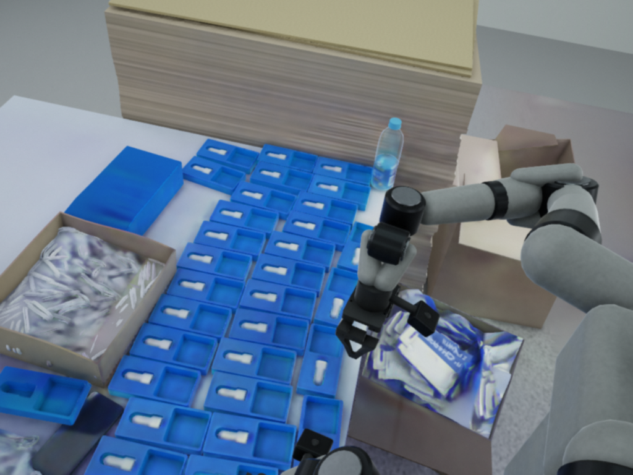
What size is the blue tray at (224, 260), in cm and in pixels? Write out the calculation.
True span ≈ 16.5 cm
Edge pixels: (181, 255), (250, 267)
Apparent span = sqrt((250 - 181)^2 + (267 - 255)^2) = 70 px
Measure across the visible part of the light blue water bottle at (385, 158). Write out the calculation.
True span ≈ 6.7 cm
Edge pixels: (375, 156), (399, 161)
Apparent span = sqrt((399 - 375)^2 + (161 - 156)^2) = 25 px
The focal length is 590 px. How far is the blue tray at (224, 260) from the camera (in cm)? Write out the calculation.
Distance from the camera = focal length * true span / apparent span = 590 * 16.5 / 70 = 139.1 cm
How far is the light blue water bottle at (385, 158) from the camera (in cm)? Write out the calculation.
Distance from the camera = focal length * true span / apparent span = 590 * 6.7 / 25 = 158.1 cm
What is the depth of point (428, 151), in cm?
163.8
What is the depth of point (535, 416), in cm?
204.2
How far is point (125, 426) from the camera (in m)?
1.08
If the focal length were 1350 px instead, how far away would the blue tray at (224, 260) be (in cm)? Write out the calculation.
Distance from the camera = focal length * true span / apparent span = 1350 * 16.5 / 70 = 318.2 cm
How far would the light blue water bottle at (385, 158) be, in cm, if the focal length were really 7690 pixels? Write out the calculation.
Distance from the camera = focal length * true span / apparent span = 7690 * 6.7 / 25 = 2060.9 cm
